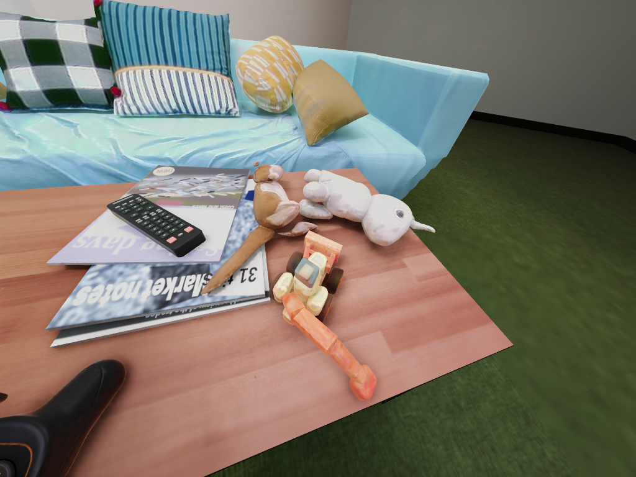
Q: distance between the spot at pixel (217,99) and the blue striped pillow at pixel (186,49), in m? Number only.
0.188

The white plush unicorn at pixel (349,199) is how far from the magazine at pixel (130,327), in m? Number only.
0.308

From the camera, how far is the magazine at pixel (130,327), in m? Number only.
0.194

